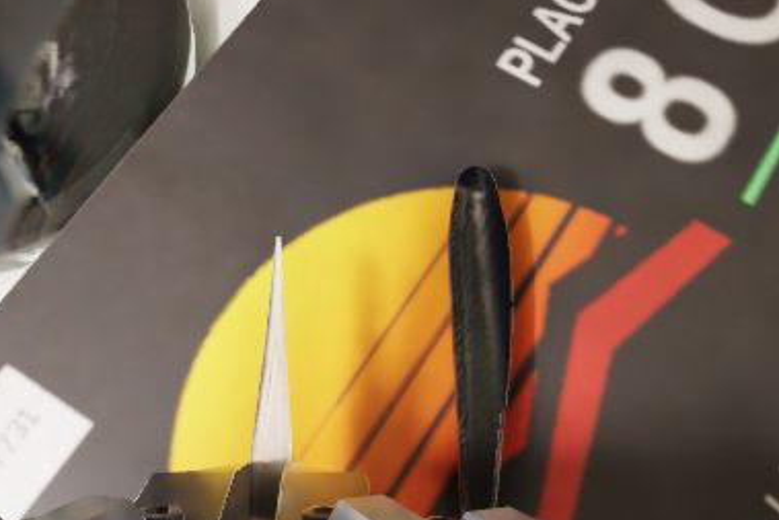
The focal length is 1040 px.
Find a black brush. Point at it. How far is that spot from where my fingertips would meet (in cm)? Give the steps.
Where the fingertips would meet: pixel (271, 476), depth ≈ 18.7 cm
Black brush: pixel (490, 253), depth ≈ 21.7 cm
Forward = object depth - fingertip depth = 21.7 - 18.7 = 3.0 cm
Right of the fingertips ≈ 4.4 cm
Down from the fingertips ≈ -4.0 cm
Straight-line distance = √(forward² + right² + down²) = √(3.0² + 4.4² + (-4.0)²) = 6.7 cm
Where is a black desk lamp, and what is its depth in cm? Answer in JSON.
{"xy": [3, 60], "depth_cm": 31.7}
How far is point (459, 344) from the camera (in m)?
0.209
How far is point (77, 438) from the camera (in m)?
0.206
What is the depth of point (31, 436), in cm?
20.6
